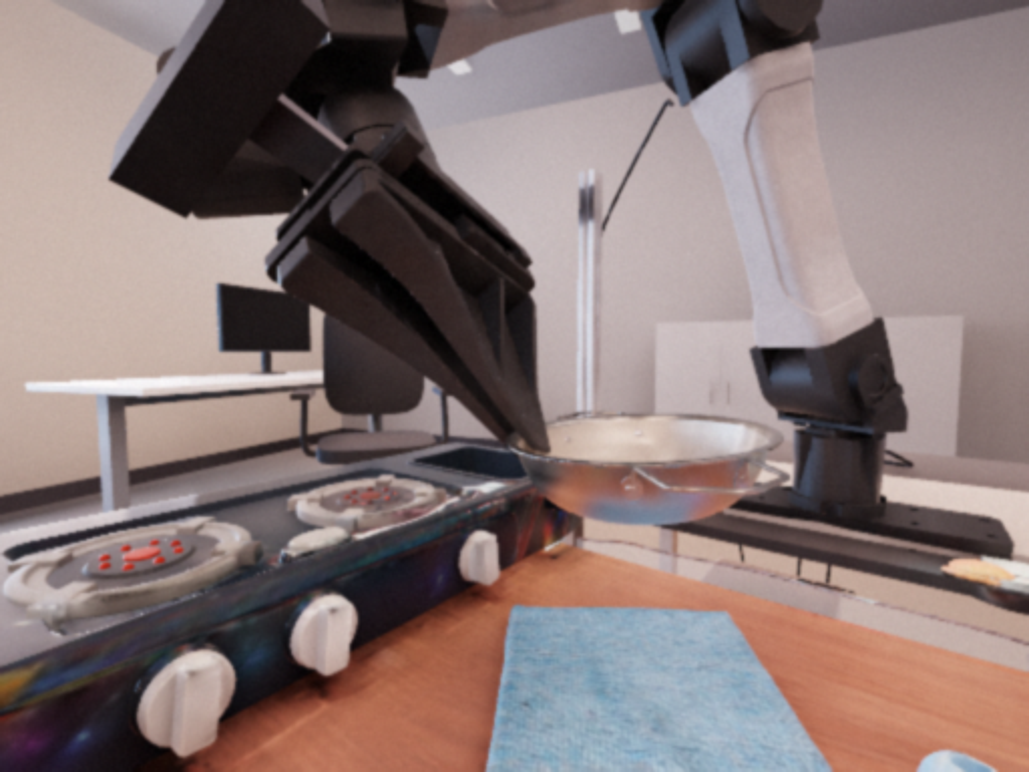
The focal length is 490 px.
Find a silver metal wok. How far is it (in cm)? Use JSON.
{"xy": [672, 487], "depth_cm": 12.3}
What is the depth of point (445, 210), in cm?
21.4
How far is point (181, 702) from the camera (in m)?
0.15
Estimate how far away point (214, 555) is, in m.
0.21
